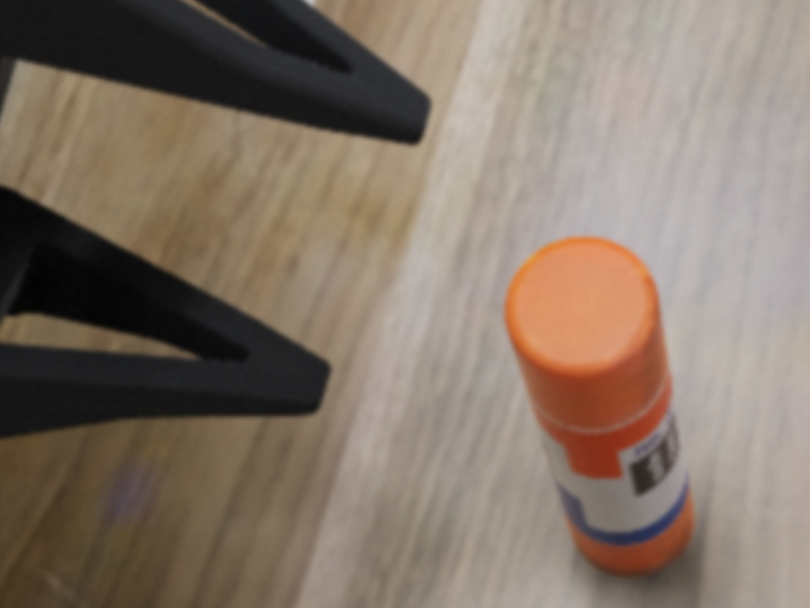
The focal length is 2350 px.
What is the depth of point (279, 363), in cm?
42.4
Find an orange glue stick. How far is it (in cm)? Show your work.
Location: (595, 471)
Edge pixels: (559, 496), (685, 458)
Apparent span = √((685 − 559)² + (496 − 458)²) = 132 px
Actual span ≈ 2.6 cm
Depth = focal length × actual span / apparent span = 2350 × 2.6 / 132 = 46.3 cm
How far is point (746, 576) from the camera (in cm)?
48.1
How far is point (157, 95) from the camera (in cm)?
55.8
